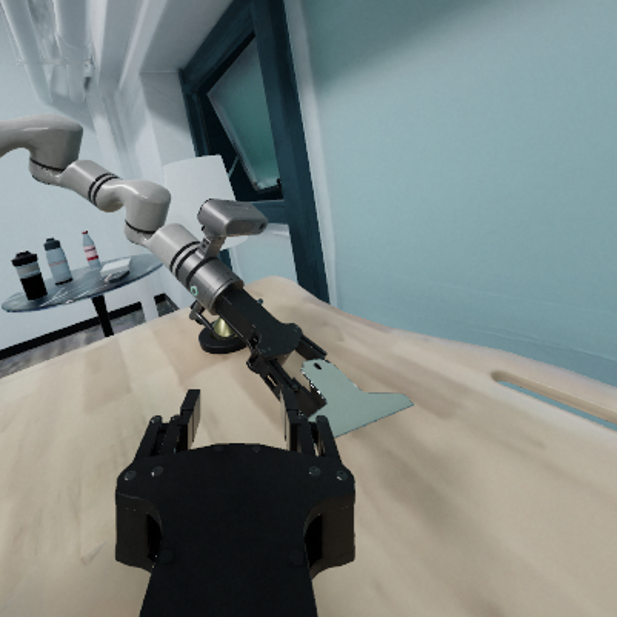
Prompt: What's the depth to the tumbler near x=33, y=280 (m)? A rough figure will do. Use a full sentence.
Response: In this image, the depth of the tumbler near x=33, y=280 is roughly 1.15 meters.

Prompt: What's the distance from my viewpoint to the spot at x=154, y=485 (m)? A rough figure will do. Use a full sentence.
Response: The camera sees the spot at x=154, y=485 at a depth of 0.12 meters.

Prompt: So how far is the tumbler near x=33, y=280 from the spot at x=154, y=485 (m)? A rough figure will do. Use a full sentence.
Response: A straight line from the tumbler near x=33, y=280 to the spot at x=154, y=485 would be 1.61 meters long.

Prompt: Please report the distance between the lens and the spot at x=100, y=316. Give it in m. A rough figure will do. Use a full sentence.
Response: Relative to the camera, the spot at x=100, y=316 sits at a depth of 1.51 meters.

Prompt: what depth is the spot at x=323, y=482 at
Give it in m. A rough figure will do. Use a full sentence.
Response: The spot at x=323, y=482 is at a depth of 0.13 meters.

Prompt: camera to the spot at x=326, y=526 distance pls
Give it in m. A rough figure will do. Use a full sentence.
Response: From where the picture was taken, the spot at x=326, y=526 is about 0.13 meters away.

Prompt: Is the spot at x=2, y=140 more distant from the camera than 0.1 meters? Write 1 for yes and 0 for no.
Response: 1

